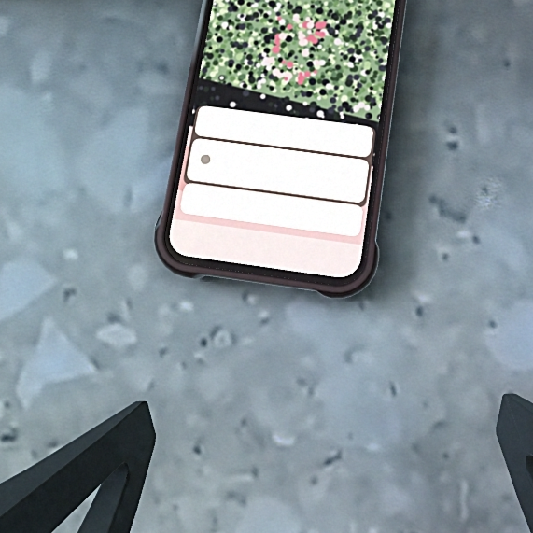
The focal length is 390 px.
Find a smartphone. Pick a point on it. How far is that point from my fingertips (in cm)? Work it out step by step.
Where the fingertips would meet: pixel (325, 415), depth ~ 10.5 cm
Smartphone: pixel (284, 77), depth ~ 15.0 cm
Ahead = object depth - fingertip depth = 15.0 - 10.5 = 4.5 cm
Right of the fingertips ~ -1.5 cm
Down from the fingertips ~ -11.3 cm
Straight-line distance = sqrt(ahead**2 + right**2 + down**2) = sqrt(4.5**2 + (-1.5)**2 + (-11.3)**2) = 12.3 cm
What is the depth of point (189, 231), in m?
0.144
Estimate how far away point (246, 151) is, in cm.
14.7
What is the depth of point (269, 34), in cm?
15.2
